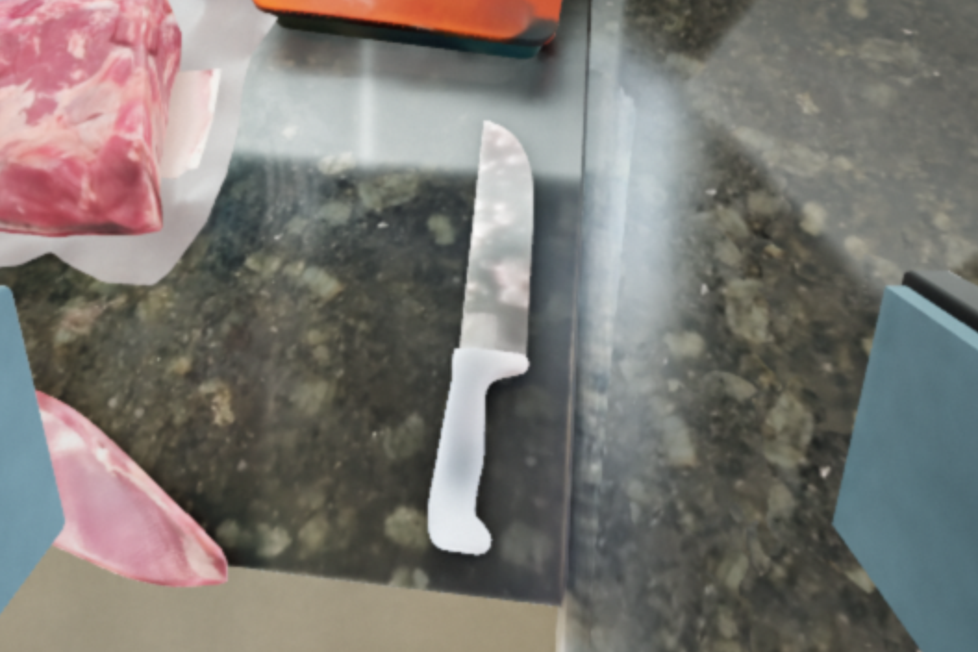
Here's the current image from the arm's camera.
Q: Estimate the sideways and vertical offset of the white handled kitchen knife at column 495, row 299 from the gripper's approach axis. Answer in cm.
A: right: 2.8cm, down: 17.0cm
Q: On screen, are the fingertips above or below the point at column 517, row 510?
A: above
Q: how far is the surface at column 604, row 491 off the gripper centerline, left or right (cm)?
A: right: 9.4cm
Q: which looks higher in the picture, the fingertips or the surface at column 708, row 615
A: the fingertips
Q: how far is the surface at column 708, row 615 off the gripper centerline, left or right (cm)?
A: right: 14.8cm
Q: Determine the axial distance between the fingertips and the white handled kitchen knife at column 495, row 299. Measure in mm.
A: 415mm
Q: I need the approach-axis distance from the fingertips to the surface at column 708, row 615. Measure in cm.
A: 25.8cm
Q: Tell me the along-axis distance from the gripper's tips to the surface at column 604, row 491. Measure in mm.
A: 309mm
